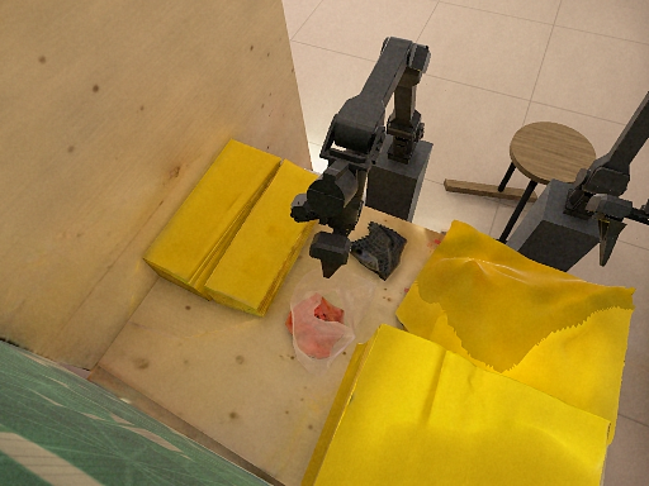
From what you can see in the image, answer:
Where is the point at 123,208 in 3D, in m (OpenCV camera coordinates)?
(-0.393, -0.068, 0.784)

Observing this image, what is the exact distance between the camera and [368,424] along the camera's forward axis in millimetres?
588

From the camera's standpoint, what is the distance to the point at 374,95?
1.971 feet

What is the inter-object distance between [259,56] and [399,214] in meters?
0.596

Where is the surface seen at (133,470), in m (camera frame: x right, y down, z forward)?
(-0.140, 0.167, 0.293)

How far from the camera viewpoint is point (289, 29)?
211.3 cm

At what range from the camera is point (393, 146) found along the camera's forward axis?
42.21 inches

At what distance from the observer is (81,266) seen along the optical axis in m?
0.737

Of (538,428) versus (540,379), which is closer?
(538,428)

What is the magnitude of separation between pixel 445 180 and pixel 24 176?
4.338 feet

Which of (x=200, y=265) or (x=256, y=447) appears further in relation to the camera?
(x=200, y=265)

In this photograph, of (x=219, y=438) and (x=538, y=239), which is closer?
(x=219, y=438)

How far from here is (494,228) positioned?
57.58 inches

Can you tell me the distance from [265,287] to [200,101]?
43.9 cm

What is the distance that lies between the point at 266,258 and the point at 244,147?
1.056ft

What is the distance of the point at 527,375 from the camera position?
2.394 ft

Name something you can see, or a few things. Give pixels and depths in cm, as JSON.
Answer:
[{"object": "translucent plastic bag", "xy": [345, 285], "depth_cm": 86.7}, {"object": "stool", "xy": [553, 156], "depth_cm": 123.5}]

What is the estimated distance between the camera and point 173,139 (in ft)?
2.783
